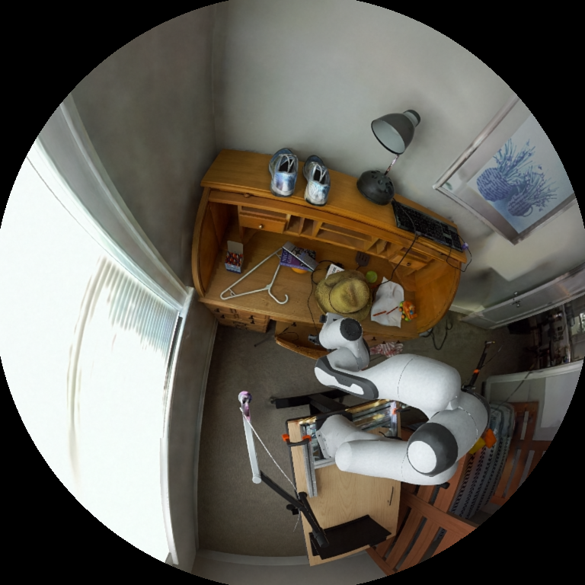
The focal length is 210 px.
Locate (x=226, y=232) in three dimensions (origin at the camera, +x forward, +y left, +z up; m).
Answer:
(1.023, 0.349, 0.317)

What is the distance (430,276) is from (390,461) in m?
1.021

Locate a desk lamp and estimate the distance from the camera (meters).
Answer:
[397,127], 0.342 meters

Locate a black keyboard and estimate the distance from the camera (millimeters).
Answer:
(428, 231), 733 millimeters

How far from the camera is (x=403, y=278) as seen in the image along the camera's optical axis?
1.138 metres

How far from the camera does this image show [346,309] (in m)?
0.923

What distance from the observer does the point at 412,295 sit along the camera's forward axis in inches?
44.59

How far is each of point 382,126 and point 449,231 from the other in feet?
2.095

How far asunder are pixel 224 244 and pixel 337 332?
735mm

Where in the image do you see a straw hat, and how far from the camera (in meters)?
(355,289), 0.931 meters

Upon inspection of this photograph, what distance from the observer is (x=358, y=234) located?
88.8cm

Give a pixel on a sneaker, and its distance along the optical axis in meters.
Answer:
(282,158), 0.590 meters

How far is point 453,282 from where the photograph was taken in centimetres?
83.3

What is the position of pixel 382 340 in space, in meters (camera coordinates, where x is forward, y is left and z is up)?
(1.277, -0.610, -0.327)

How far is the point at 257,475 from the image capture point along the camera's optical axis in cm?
40.8

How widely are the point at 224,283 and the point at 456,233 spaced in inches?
47.24

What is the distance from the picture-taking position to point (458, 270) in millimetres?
804

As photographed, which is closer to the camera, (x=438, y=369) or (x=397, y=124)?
(x=438, y=369)

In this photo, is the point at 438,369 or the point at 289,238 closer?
the point at 438,369

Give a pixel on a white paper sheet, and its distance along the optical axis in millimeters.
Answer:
(389,291), 1081 millimeters

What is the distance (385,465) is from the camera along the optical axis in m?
0.342
